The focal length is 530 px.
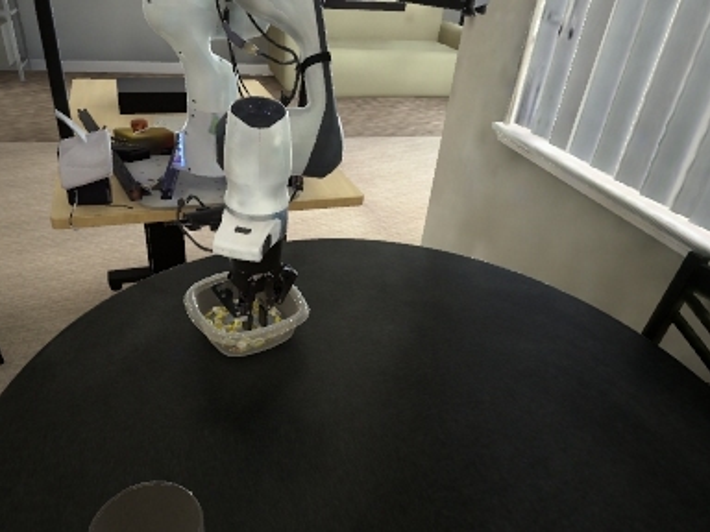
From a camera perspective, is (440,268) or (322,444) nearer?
(322,444)

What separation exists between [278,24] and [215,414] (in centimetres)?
54.4

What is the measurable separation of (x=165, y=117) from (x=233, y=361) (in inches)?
42.72

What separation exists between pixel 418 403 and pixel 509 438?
0.13 meters

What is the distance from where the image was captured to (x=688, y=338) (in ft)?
3.21

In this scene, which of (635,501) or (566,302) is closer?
(635,501)

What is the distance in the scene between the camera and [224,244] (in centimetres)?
66.4

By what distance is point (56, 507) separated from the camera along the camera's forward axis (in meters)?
0.56

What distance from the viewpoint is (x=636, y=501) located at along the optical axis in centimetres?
66.5

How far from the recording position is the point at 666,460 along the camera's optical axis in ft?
2.38

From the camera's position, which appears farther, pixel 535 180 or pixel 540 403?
pixel 535 180

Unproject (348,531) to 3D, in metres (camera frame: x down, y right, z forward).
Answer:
(0.293, -0.008, 0.585)

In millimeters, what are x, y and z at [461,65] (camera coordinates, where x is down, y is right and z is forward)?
(-661, 348, 1759)

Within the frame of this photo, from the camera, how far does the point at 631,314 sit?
1.20m

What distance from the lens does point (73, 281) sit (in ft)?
7.05

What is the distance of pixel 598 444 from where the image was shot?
28.99 inches

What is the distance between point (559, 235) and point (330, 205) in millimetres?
607
